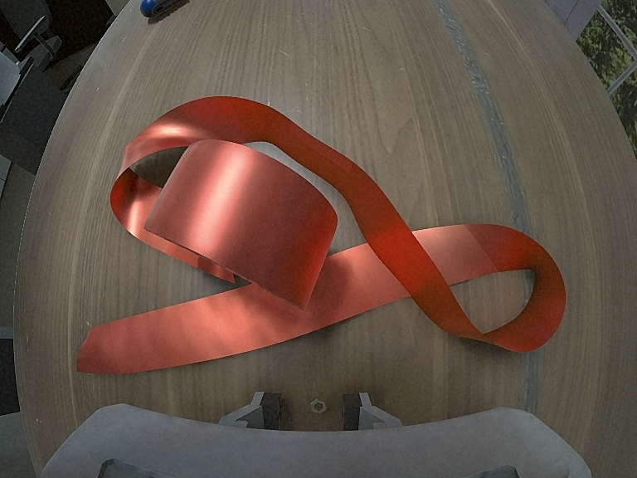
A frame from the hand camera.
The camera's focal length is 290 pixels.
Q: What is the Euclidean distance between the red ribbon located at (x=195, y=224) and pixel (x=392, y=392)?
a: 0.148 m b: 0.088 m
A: a: 0.148 m
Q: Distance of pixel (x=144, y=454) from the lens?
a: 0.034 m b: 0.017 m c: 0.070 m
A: c: 0.070 m
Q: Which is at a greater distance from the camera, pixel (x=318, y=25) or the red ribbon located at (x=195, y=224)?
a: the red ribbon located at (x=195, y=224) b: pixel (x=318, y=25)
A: b: pixel (x=318, y=25)
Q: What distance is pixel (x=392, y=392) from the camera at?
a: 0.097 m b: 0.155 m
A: b: 0.155 m
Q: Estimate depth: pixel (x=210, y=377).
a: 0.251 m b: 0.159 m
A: b: 0.159 m
